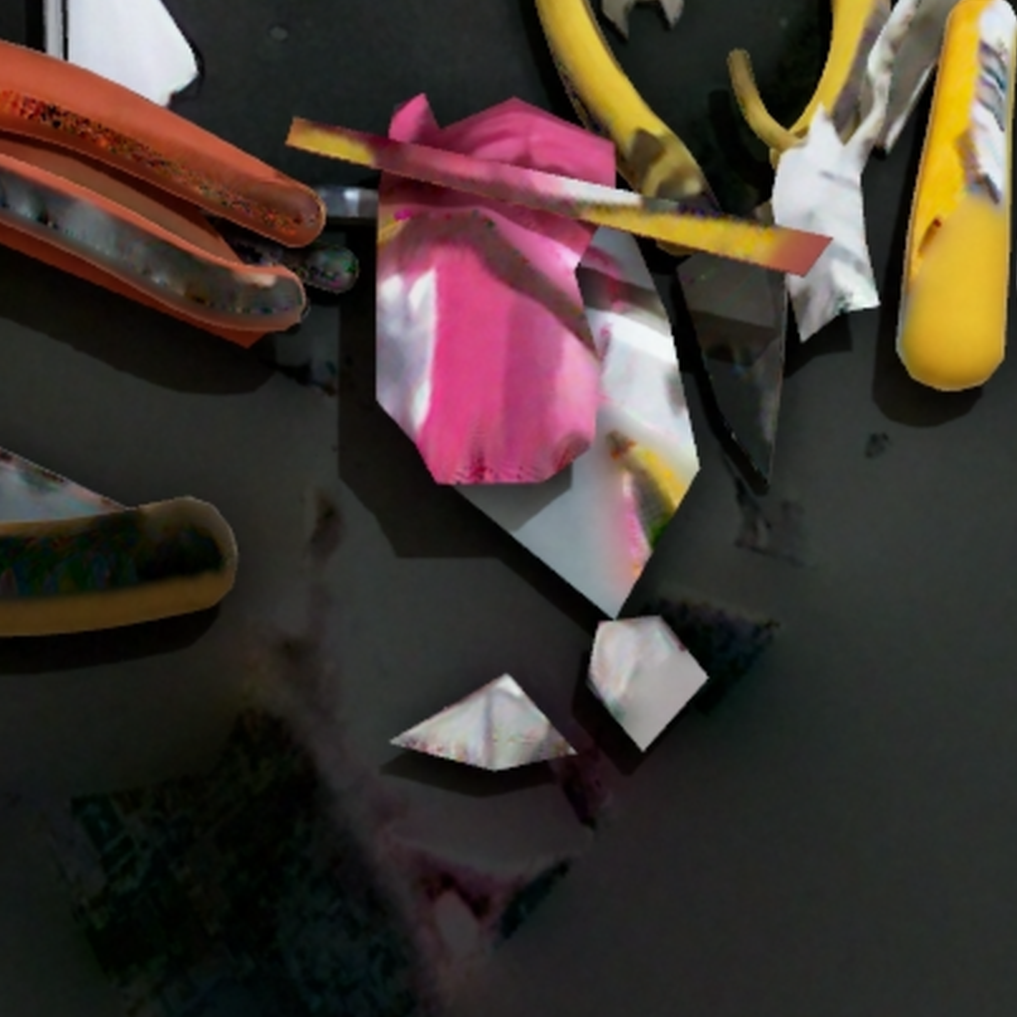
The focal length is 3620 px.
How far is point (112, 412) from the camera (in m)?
0.959
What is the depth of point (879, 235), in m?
0.960
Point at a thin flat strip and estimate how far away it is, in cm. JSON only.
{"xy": [682, 225], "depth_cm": 91.5}
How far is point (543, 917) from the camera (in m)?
0.919
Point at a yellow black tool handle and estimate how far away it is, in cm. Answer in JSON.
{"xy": [84, 594], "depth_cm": 91.6}
